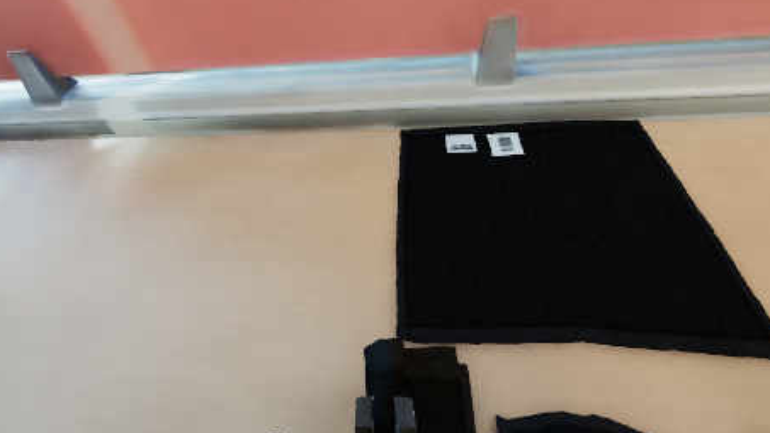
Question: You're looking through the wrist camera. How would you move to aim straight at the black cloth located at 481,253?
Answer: Roughly 4.3 inches to the right and 0.3 inches up.

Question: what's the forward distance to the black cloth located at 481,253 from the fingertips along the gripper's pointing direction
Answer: Something like 8.3 inches.

